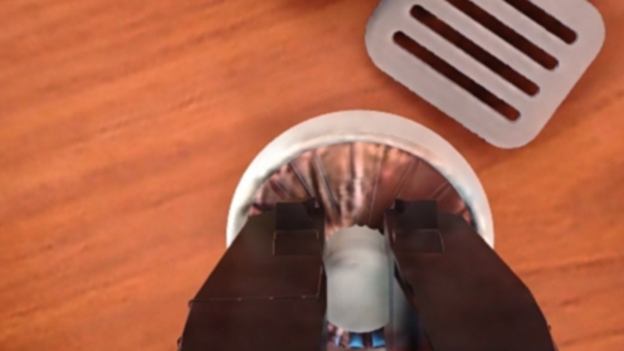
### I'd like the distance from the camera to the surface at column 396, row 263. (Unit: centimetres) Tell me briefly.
Somewhere near 10.8 centimeters.

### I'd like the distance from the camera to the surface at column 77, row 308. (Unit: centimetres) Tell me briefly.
Somewhere near 18.7 centimeters.

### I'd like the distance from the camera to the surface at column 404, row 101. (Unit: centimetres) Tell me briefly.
Somewhere near 16.8 centimeters.

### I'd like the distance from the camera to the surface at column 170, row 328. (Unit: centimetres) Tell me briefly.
Somewhere near 18.7 centimeters.

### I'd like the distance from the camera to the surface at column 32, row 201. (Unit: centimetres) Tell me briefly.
Somewhere near 17.9 centimeters.

